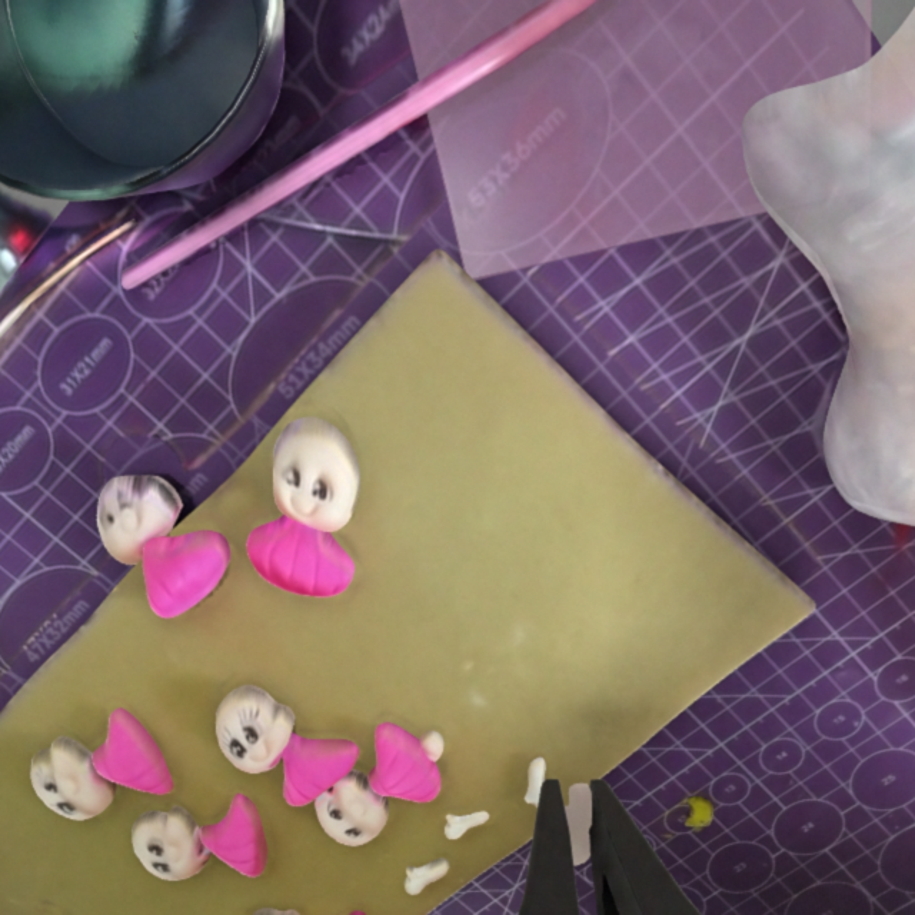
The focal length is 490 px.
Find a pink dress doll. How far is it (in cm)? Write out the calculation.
Pixel: (186, 574)
Opposite edges: (104, 489), (208, 593)
Apparent span = √((208 − 104)² + (593 − 489)²) = 147 px
Actual span ≈ 4.0 cm
Depth = focal length × actual span / apparent span = 490 × 4.0 / 147 = 13.3 cm
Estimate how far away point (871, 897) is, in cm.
17.7
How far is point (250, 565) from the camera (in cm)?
13.6
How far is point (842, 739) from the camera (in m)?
0.161
